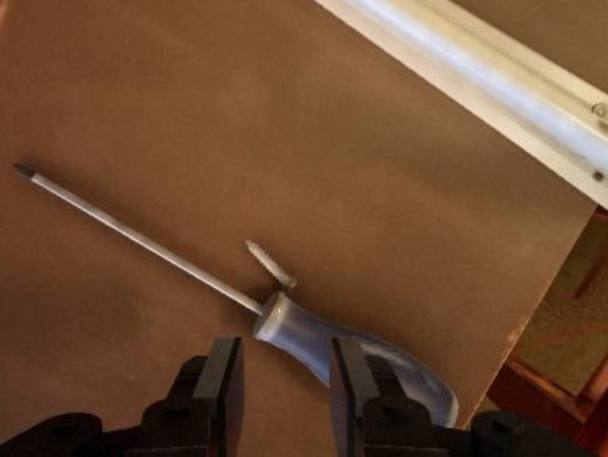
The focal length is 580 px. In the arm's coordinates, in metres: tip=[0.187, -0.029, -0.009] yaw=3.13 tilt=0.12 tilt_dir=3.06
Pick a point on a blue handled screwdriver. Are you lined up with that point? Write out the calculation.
Blue handled screwdriver: pixel (273, 318)
Going straight down, the gripper lands at: (262, 293)
Offset right in the image: about 0.002 m
Offset up in the image: about -0.003 m
Image right, in the arm's axes = (cos(yaw), sin(yaw)) = (cos(3.13), sin(3.13)) = (-1.000, 0.012)
Image up, in the arm's axes = (-sin(yaw), cos(yaw)) = (-0.012, -1.000)
Move = offset right * image right + offset up * image up = 0.002 * (-1.000, 0.012) + (-0.003) * (-0.012, -1.000) = (-0.002, 0.003) m
Goal = tip + move = (0.187, -0.029) + (-0.002, 0.003) = (0.185, -0.026) m
Length of the move = sqrt((-0.002)^2 + 0.003^2) = 0.004 m
Lined up (within 0.02 m)? 0.004 < 0.02, so yes
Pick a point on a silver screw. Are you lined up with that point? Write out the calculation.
Silver screw: pixel (289, 285)
Going straight down, the gripper lands at: (262, 293)
Offset right in the image: about 0.010 m
Offset up in the image: about 0.005 m
Image right, in the arm's axes = (cos(yaw), sin(yaw)) = (cos(3.13), sin(3.13)) = (-1.000, 0.012)
Image up, in the arm's axes = (-sin(yaw), cos(yaw)) = (-0.012, -1.000)
Move = offset right * image right + offset up * image up = 0.010 * (-1.000, 0.012) + 0.005 * (-0.012, -1.000) = (-0.010, -0.005) m
Goal = tip + move = (0.187, -0.029) + (-0.010, -0.005) = (0.177, -0.034) m
Length of the move = sqrt((-0.010)^2 + (-0.005)^2) = 0.011 m
Lined up (within 0.02 m)? 0.011 < 0.02, so yes
